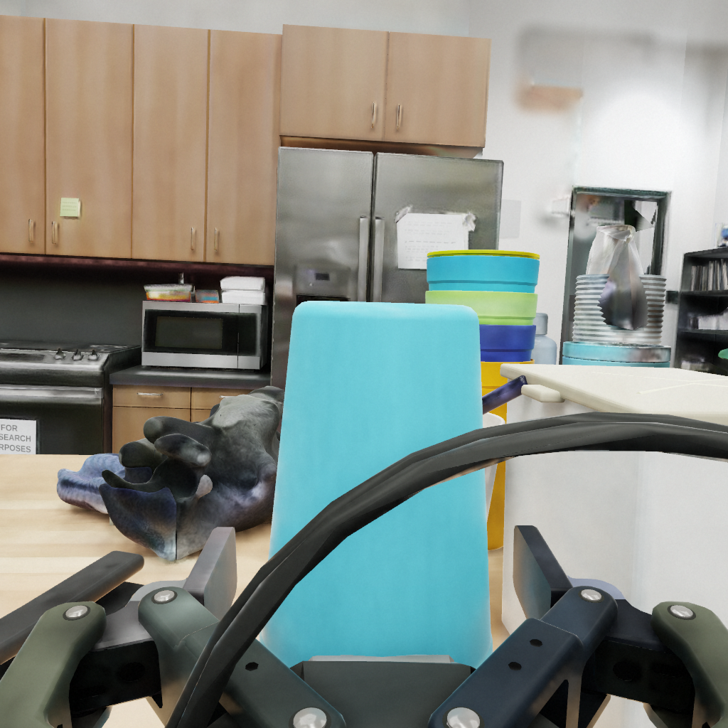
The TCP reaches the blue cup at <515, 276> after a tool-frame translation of 107 millimetres to the right, 71 millimetres up and 267 millimetres forward.
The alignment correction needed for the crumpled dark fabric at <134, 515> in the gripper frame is 164 millimetres to the left and 91 millimetres down.
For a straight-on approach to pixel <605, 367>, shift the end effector 139 millimetres to the right and 23 millimetres up.
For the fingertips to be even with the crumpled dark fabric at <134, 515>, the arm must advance 217 millimetres.
